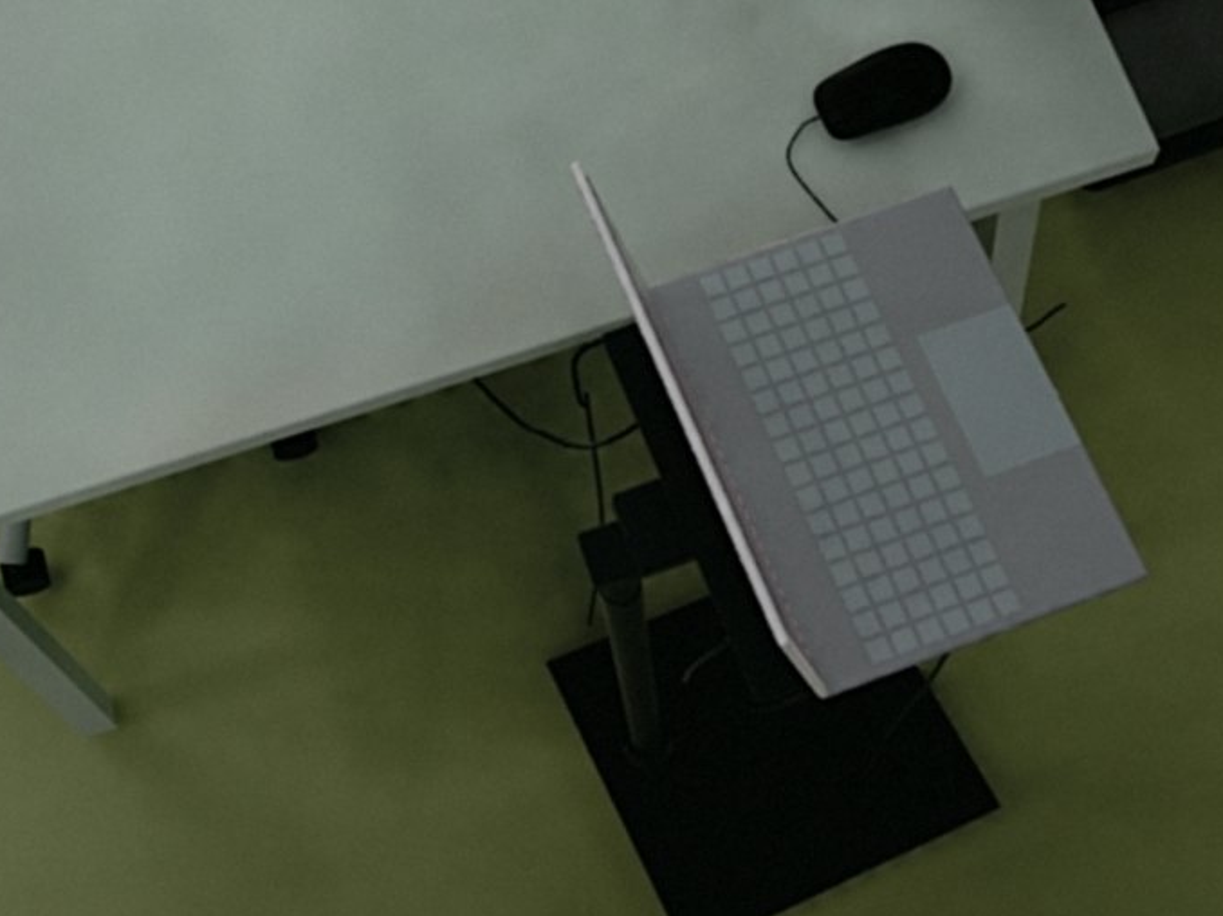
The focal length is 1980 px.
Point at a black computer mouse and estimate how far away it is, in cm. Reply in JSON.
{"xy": [866, 91], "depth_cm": 158.6}
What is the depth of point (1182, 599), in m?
2.19
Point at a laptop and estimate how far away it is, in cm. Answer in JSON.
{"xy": [837, 366], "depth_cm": 135.9}
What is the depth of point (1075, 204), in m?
2.35
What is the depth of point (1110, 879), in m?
2.11
